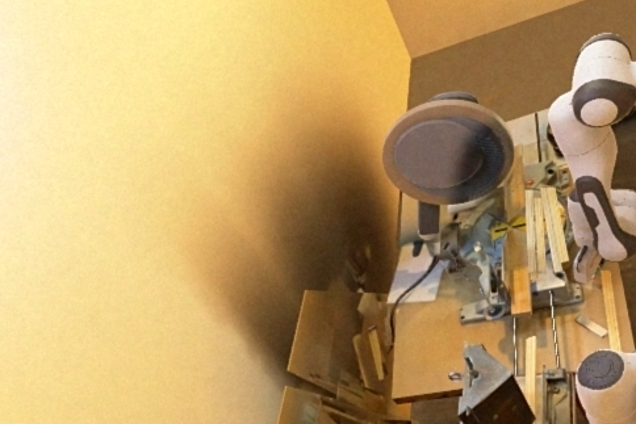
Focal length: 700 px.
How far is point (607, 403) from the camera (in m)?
1.056
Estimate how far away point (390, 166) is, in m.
1.871
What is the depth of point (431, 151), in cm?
179.2
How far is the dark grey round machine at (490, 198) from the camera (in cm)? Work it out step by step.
True span: about 65.2 cm
Endpoints: (437, 95), (555, 325)
Span in pixels = sqrt((555 - 437)^2 + (325 - 95)^2) = 259 px
Distance from the camera = focal length * true span / span in pixels = 700 * 65.2 / 259 = 176.2 cm
